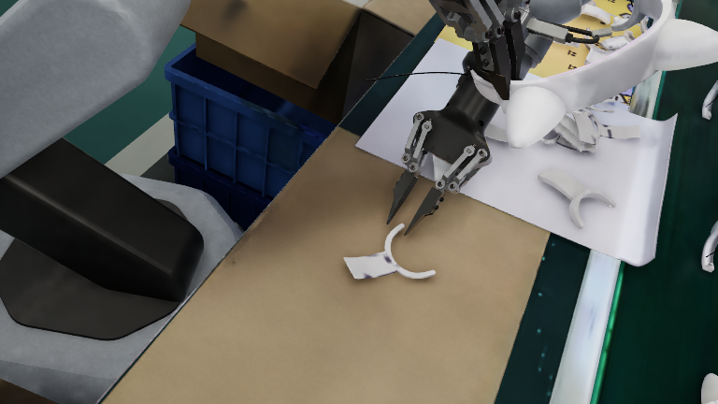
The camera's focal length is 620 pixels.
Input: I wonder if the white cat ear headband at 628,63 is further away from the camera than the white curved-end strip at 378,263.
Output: no
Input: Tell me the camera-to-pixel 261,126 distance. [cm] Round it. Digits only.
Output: 123
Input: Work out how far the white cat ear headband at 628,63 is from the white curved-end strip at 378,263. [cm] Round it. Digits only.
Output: 31
